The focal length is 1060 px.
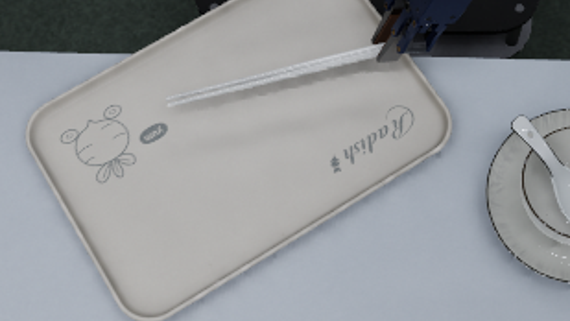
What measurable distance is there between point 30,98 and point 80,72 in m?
0.057

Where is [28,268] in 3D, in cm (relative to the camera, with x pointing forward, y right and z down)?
(106.2, -25.1, 10.6)

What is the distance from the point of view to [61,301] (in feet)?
3.435

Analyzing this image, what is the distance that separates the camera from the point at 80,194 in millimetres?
1080

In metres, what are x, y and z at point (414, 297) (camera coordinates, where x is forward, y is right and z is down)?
(1.018, 0.125, 0.134)

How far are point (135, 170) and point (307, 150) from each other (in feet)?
0.573

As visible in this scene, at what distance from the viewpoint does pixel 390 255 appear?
1.035 metres

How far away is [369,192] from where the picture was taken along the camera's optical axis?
1.044m

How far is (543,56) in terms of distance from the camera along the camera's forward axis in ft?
5.994

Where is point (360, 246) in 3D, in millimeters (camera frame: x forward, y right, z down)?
(1041, 75, 85)

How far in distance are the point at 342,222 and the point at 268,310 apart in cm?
11.4

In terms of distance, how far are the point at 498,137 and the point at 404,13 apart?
0.191m

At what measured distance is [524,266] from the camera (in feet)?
3.345

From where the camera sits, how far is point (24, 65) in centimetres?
114.0

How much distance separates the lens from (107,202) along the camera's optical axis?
1075 millimetres

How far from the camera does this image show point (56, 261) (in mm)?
1062

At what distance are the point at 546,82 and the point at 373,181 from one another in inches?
8.38
